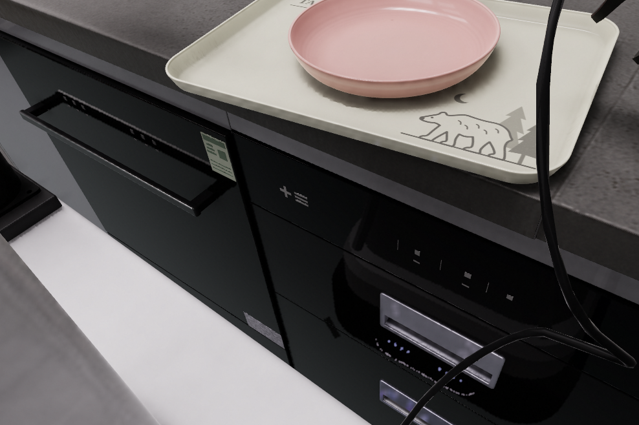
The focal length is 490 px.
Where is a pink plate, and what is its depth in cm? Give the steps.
Position in the image: (378, 52)
Edges: (288, 41), (497, 41)
Apparent size = 497 - 288 = 209 px
Real size: about 19.7 cm
Depth = focal length * real size / apparent size = 490 * 19.7 / 209 = 46.2 cm
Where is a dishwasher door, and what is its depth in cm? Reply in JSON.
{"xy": [156, 195], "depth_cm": 84.7}
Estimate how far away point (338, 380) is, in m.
0.907
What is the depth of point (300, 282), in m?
0.736
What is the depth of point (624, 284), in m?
0.385
